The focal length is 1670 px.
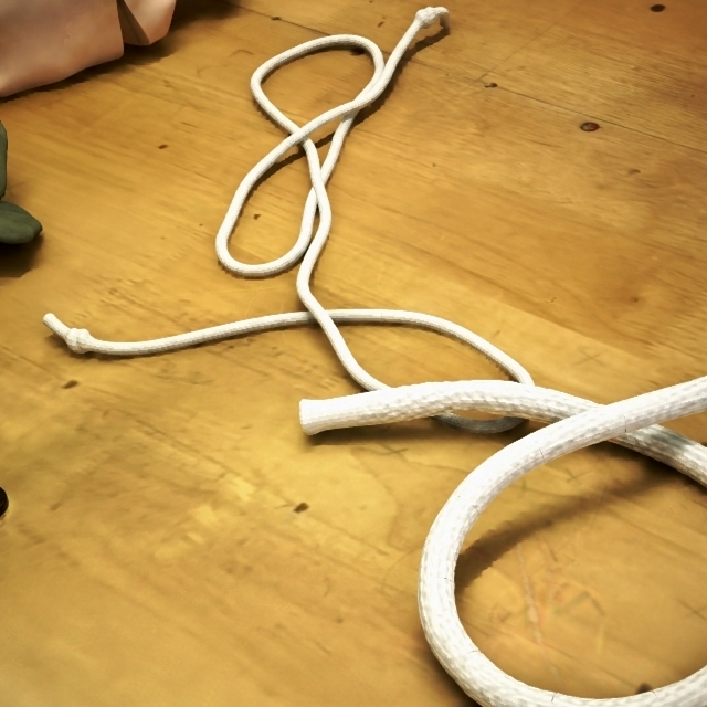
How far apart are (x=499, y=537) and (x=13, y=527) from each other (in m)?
0.196

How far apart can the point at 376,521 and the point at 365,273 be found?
6.55 inches

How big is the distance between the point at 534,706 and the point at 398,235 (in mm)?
305

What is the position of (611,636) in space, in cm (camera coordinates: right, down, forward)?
(9.2, 10.1, 59.3)

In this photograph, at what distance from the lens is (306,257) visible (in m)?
0.784

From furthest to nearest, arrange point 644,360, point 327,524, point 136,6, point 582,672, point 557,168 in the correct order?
point 136,6, point 557,168, point 644,360, point 327,524, point 582,672

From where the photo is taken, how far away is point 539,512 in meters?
0.646

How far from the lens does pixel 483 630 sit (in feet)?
1.975

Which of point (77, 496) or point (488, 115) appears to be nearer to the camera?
point (77, 496)

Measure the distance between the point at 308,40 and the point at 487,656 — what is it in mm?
480

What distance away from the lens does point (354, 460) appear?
0.681m

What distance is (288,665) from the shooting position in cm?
59.9

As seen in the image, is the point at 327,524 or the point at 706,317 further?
the point at 706,317

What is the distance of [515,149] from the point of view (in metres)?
0.851

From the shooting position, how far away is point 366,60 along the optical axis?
94.2 centimetres

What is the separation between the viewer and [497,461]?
2.030ft

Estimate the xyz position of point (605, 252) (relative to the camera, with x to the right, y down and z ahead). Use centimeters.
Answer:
(11.7, -4.7, 77.3)
